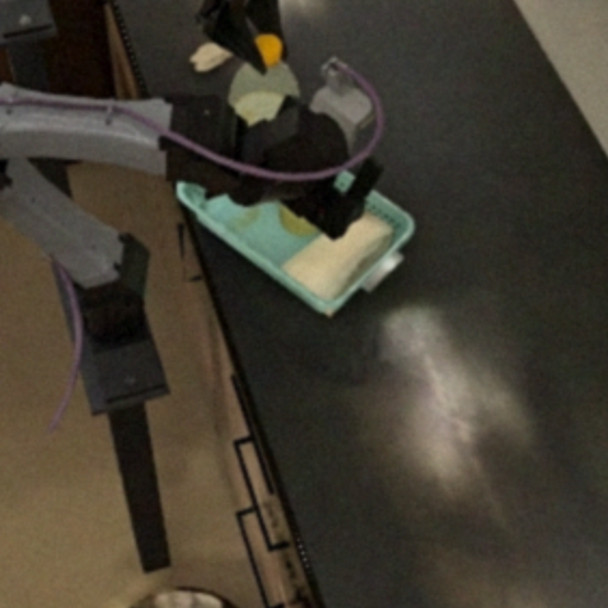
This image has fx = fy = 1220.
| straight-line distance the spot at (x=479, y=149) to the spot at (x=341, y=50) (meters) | 0.26 |
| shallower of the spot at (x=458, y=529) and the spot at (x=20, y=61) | spot at (x=458, y=529) |
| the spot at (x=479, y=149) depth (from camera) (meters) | 1.69 |
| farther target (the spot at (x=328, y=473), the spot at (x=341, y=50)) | spot at (x=341, y=50) |
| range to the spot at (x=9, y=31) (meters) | 1.75 |
